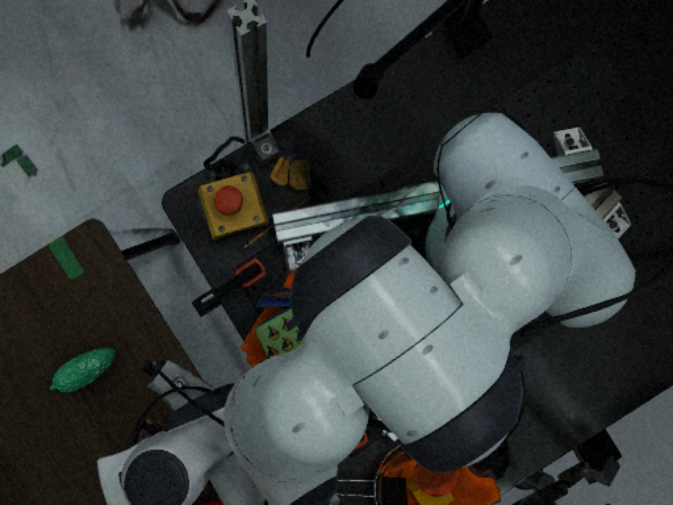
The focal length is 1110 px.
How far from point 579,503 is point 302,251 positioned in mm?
1024

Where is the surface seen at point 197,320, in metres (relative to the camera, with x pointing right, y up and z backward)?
(-0.278, -0.136, -2.228)

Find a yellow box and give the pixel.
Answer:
(233,216)

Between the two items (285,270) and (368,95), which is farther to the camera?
(285,270)

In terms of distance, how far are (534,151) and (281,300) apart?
448 millimetres

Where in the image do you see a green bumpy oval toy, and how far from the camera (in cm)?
[78,371], 151.0 cm

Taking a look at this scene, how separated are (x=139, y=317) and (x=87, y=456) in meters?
0.21

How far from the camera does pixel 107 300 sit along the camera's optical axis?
156.1 cm

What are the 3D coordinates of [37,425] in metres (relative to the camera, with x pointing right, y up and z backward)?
(-0.415, -0.240, -1.542)

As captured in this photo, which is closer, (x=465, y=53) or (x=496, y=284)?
(x=496, y=284)

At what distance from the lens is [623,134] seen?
1569 mm

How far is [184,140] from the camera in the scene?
225.5 cm

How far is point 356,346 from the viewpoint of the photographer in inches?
33.82

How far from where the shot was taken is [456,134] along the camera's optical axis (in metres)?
1.14

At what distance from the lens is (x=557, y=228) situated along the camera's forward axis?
949mm

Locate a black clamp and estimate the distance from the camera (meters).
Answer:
(201, 303), 1.485 meters

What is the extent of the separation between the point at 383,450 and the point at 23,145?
110.8cm

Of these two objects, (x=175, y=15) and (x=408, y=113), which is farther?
(x=175, y=15)

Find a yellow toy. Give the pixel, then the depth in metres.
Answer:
[279, 170], 1.535 metres

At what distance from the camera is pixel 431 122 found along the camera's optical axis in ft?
5.14

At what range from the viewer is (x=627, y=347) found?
155.7 cm
